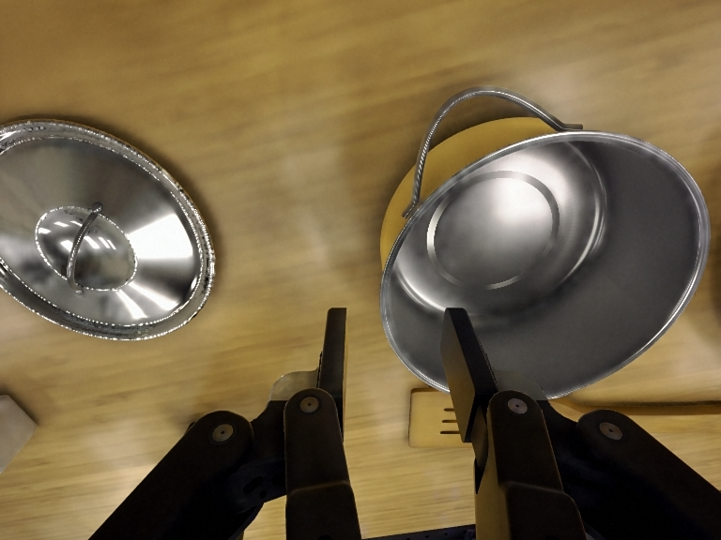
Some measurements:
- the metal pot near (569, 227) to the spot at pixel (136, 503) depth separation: 12.0 centimeters
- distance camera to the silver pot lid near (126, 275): 19.1 centimeters
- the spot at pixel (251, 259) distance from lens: 19.5 centimeters
